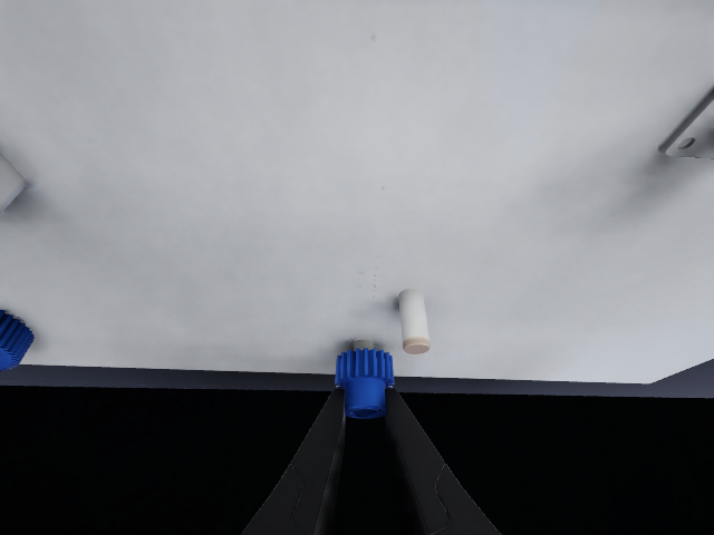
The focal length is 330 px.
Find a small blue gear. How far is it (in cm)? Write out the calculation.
Pixel: (356, 369)
Edge pixels: (364, 349), (364, 418)
Size in the image = 418 - 349 = 69 px
Actual size ≈ 2.6 cm
Depth = focal length · actual size / size in the image = 330 · 2.6 / 69 = 12.4 cm
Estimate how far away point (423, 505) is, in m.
0.076
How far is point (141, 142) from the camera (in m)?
0.061
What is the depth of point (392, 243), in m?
0.084
